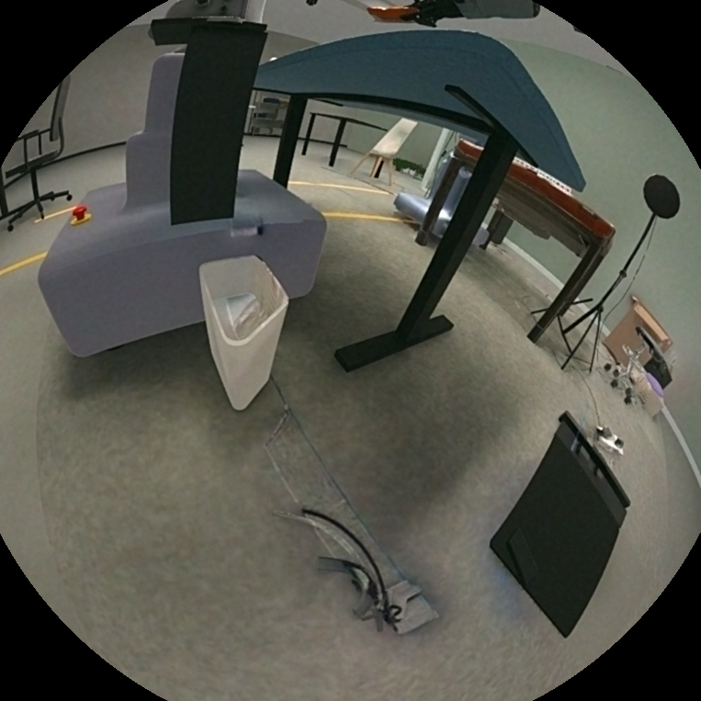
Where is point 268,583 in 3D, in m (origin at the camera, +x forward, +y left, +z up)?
(0.351, 0.149, -0.424)

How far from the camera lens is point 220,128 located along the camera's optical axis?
34.3 cm

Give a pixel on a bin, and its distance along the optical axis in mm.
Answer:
[231, 286], 588 mm

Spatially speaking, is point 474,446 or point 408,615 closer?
point 408,615

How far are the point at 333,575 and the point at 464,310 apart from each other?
117.0 cm

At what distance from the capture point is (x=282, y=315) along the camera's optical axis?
499 mm

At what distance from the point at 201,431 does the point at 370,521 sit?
1.350 feet

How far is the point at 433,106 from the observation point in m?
0.486

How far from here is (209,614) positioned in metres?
0.270

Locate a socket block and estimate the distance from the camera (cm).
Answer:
[602, 434], 83.3 cm

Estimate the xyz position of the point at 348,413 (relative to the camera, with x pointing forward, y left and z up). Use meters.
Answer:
(0.664, 0.005, -0.157)

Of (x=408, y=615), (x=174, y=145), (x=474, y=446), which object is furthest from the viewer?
(x=474, y=446)

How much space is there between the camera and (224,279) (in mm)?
566

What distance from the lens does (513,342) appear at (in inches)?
45.77

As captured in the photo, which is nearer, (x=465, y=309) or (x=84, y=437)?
(x=84, y=437)

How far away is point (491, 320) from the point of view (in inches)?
48.70

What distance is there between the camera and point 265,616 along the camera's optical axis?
30.1 cm

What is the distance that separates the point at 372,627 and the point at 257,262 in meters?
0.816

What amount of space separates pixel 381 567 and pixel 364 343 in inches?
23.61
